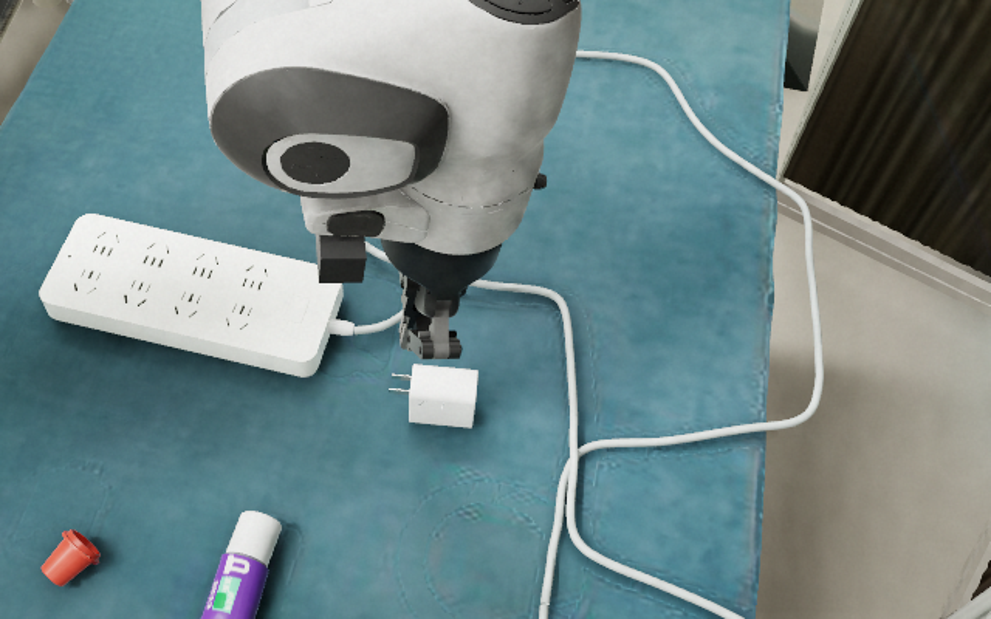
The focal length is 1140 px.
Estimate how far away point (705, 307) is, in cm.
98.4
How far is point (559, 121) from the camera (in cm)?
108.4
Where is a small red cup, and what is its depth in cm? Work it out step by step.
Pixel: (73, 551)
Edges: (49, 578), (88, 540)
Size in the image = sqrt((88 - 49)**2 + (578 - 540)**2) = 54 px
Real size ~ 3.9 cm
Depth = focal length * real size / size in the image = 1140 * 3.9 / 54 = 82.3 cm
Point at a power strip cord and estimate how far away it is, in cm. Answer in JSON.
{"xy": [627, 58], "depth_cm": 112.7}
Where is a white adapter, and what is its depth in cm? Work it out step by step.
Pixel: (446, 406)
Edges: (389, 391), (475, 399)
Size in the image = sqrt((475 - 389)**2 + (399 - 391)**2) = 86 px
Real size ~ 6.7 cm
Depth = focal length * real size / size in the image = 1140 * 6.7 / 86 = 88.8 cm
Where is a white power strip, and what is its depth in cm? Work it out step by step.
Pixel: (115, 260)
Edges: (54, 261), (353, 331)
Size in the image = sqrt((353 - 54)**2 + (331 - 261)**2) = 307 px
Real size ~ 24.9 cm
Depth = focal length * real size / size in the image = 1140 * 24.9 / 307 = 92.5 cm
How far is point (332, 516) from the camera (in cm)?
85.7
